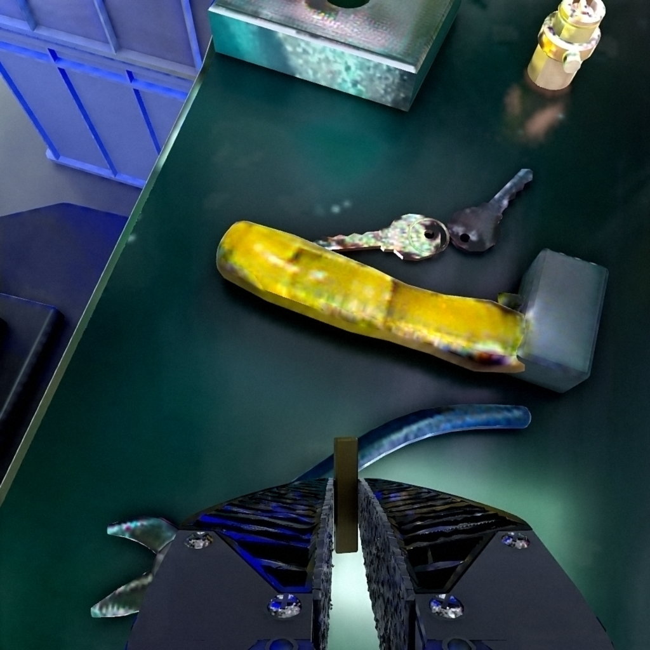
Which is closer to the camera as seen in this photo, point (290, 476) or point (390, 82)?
point (290, 476)

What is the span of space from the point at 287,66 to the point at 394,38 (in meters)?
0.05

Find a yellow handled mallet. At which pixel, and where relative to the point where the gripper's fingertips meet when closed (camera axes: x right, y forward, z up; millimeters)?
[338, 298], offset (0, 53, 56)

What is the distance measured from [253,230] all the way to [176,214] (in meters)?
0.05

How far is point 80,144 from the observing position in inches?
41.40

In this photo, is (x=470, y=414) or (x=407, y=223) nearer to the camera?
(x=470, y=414)

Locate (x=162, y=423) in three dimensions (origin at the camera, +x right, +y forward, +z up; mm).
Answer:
(-61, 200, -37)

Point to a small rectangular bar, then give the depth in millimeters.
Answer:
[346,452], 141 millimeters

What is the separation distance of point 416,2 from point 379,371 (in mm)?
176

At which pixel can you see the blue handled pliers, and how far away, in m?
[508,415], 0.195 m

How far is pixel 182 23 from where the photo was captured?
69.8 centimetres

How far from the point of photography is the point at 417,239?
0.23m

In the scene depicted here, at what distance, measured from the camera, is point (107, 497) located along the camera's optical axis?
0.19 metres

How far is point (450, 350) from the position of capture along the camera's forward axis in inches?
7.75

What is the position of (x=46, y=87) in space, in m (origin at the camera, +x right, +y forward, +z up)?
(-0.475, 0.920, 0.406)

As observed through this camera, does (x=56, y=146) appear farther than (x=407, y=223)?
Yes

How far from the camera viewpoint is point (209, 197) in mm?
239

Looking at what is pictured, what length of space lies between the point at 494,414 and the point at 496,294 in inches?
2.15

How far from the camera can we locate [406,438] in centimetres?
19.2

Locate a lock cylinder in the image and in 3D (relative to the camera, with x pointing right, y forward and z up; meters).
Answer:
[563,39], at (0.108, 0.244, 0.129)

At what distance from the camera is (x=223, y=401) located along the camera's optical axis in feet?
0.67
